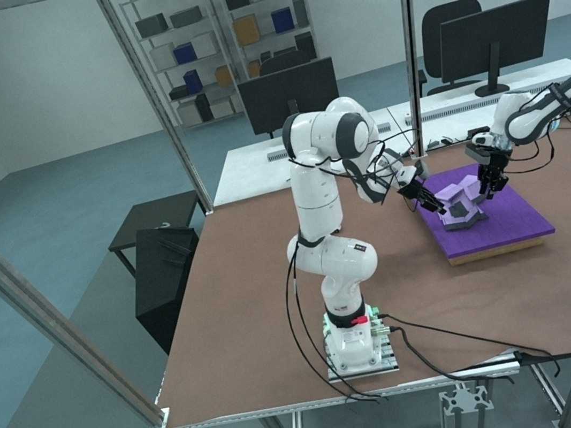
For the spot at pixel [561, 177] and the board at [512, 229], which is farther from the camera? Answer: Comparing how far the spot at pixel [561, 177] and the board at [512, 229] are from the camera, the farther is the spot at pixel [561, 177].
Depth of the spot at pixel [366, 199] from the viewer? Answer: Looking through the camera, the spot at pixel [366, 199] is about 3.8 feet away.
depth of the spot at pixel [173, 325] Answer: The spot at pixel [173, 325] has a depth from the camera of 6.3 feet.
